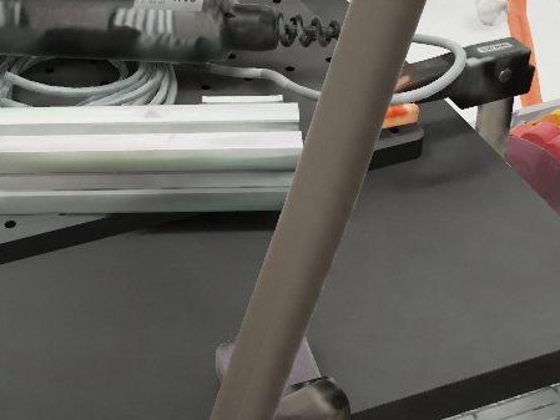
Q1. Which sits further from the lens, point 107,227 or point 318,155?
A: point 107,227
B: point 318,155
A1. A

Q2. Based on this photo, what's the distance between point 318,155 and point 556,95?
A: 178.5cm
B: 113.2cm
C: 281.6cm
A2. A

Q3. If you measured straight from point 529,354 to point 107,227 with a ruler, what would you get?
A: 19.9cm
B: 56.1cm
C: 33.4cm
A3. A

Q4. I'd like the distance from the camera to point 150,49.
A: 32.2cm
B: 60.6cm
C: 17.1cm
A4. B

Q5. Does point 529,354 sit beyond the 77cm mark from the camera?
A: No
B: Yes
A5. A

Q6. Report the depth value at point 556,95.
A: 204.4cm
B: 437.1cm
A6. A

